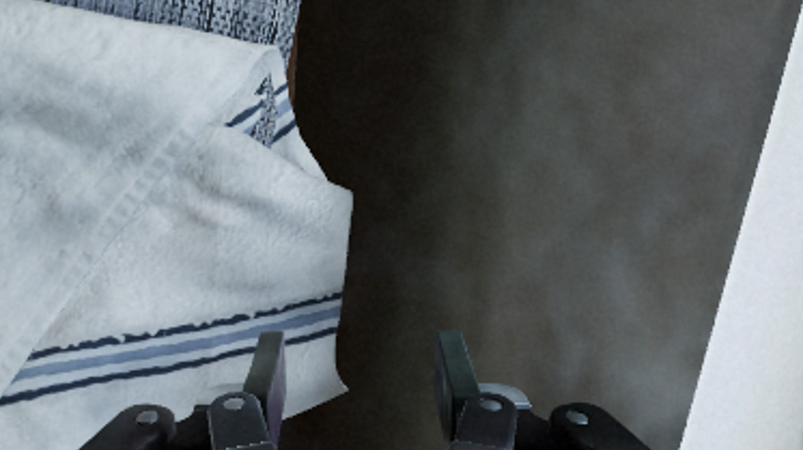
1. Lateral shift needed to align the end effector with point (483,69)?
A. left 5.0 centimetres
B. right 5.0 centimetres
B.
2. How far past the fingertips, in the pointing direction, is point (442,229)?
A. 9.8 centimetres
B. 3.0 centimetres
C. 5.4 centimetres
A.
3. Move the jaws to point at point (222,371): how far each way?
A. right 4.9 centimetres, down 2.3 centimetres
B. left 4.9 centimetres, down 2.3 centimetres
C. left 4.9 centimetres, up 2.3 centimetres
D. right 4.9 centimetres, up 2.3 centimetres
B.
4. how far ahead of the gripper tips is point (483,69) along its axis
A. 5.4 centimetres
B. 8.7 centimetres
B.
5. Quick one: depth of point (222,371)?
A. 39.9 centimetres
B. 8.2 centimetres
C. 13.9 centimetres
D. 23.5 centimetres
D.
